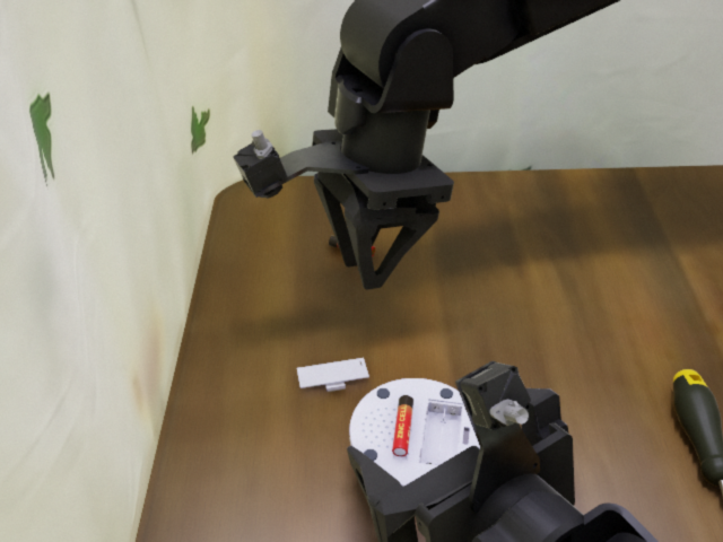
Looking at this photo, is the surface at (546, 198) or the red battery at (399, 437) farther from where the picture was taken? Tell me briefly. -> Farther: the surface at (546, 198)
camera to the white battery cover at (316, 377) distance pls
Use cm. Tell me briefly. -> Estimated at 61.8 centimetres.
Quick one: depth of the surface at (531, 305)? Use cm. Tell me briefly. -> About 68.0 centimetres from the camera.
